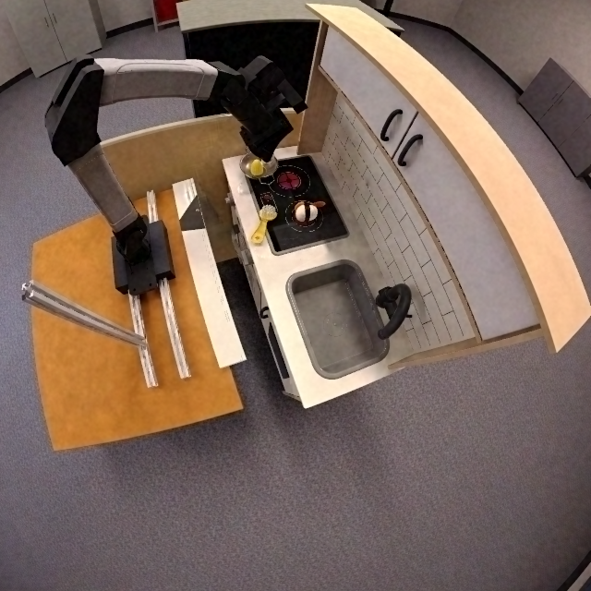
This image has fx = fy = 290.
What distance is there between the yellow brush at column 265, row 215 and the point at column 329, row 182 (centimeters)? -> Roughly 20.7 cm
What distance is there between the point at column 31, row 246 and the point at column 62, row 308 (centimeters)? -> Roughly 158.0 cm
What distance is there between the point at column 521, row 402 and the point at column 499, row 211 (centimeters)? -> Roughly 168.6 cm
